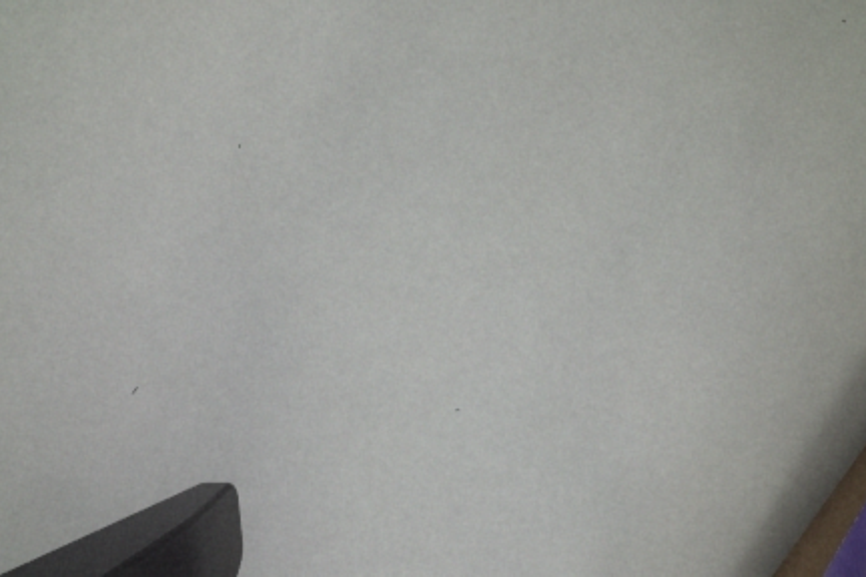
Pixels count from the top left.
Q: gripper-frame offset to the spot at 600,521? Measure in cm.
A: The TCP reaches the spot at 600,521 after a tool-frame translation of 1.9 cm right, 8.8 cm down and 15.8 cm forward.
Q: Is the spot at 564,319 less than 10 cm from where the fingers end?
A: no
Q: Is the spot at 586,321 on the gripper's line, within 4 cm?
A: yes
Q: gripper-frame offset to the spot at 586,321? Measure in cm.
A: Shift 1.4 cm right, 2.5 cm down and 16.8 cm forward.
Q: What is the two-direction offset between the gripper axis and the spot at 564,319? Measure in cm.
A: In the tool frame, pointing the fingers straight at the spot at 564,319 calls for a shift of 0.7 cm right and 2.4 cm down.
